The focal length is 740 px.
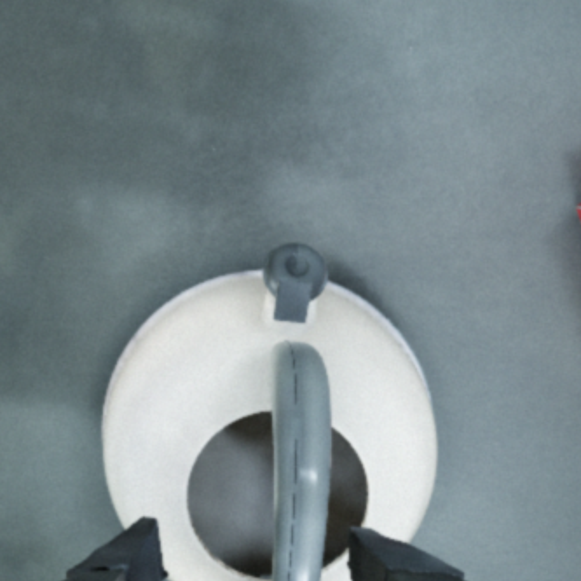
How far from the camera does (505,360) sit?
0.970 ft

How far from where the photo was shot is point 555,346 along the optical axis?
0.296m

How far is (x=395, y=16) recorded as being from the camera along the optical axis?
0.274 meters

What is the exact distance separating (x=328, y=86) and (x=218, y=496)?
0.164 meters

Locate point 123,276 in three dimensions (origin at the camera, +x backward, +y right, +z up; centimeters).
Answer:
(-27.9, -6.4, 0.5)

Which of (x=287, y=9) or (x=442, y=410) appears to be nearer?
(x=287, y=9)

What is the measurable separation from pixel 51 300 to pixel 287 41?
132mm

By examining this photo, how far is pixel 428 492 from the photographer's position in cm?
25.1

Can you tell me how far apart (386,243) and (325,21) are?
0.278 feet

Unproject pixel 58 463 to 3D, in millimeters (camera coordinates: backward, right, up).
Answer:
(-287, -92, -69)

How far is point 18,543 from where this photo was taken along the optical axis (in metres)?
0.291

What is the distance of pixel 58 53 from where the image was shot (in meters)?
0.266

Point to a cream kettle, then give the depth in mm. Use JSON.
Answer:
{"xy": [253, 442], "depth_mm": 289}

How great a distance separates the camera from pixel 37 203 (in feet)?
0.896

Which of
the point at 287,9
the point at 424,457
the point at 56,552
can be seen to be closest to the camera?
the point at 424,457

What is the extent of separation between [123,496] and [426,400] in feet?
0.351

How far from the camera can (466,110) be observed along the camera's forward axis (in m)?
0.281

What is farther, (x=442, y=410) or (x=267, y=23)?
(x=442, y=410)
